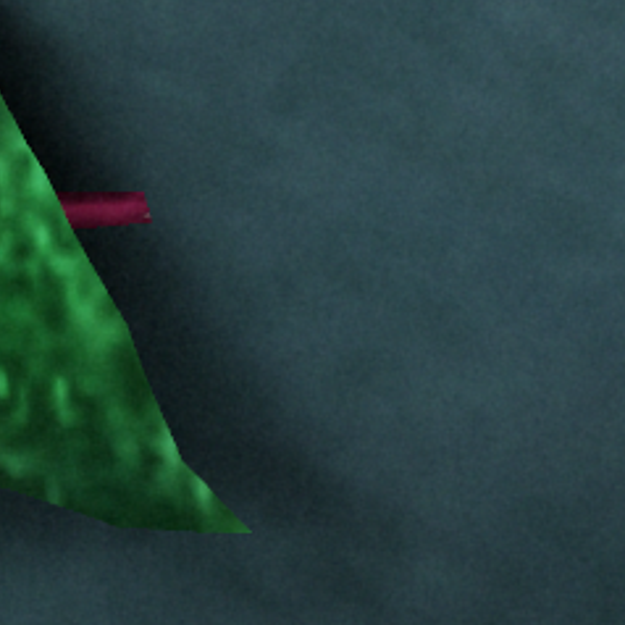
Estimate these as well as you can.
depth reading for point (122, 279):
17.7 cm
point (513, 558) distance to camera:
17.3 cm
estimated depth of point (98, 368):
13.8 cm
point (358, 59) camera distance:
16.9 cm
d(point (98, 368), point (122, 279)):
4.0 cm
